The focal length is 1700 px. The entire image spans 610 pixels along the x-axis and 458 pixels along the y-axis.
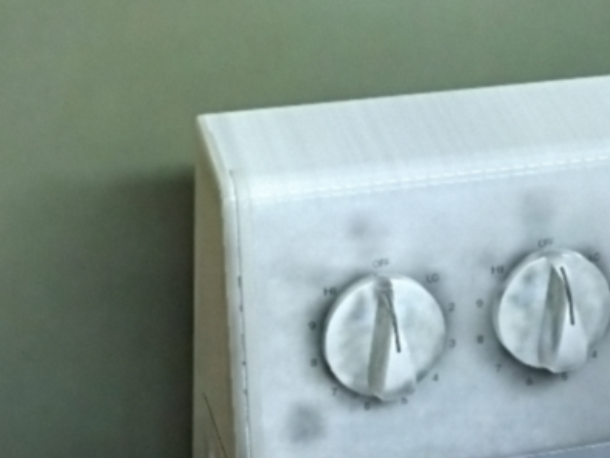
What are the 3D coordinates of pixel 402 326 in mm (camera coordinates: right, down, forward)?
(40, 40, 688)

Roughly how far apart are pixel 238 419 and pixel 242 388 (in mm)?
14

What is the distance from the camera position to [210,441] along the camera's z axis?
76.4cm

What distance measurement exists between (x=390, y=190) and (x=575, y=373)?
0.121 m

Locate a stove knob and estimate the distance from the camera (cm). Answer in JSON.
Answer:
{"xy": [553, 300], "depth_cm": 69.6}

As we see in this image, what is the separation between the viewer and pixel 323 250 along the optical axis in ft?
2.241

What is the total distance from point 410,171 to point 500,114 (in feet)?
0.190

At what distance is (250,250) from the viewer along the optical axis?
2.211 ft

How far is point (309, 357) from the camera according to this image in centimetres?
69.5

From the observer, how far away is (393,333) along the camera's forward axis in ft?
2.205

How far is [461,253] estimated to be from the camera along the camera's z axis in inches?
27.50

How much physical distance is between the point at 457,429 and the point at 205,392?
11.6cm

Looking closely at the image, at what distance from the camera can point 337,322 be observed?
68.3cm

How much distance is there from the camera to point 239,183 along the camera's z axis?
66.9 cm

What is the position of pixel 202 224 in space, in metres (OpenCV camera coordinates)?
(-0.043, -0.002, 0.719)
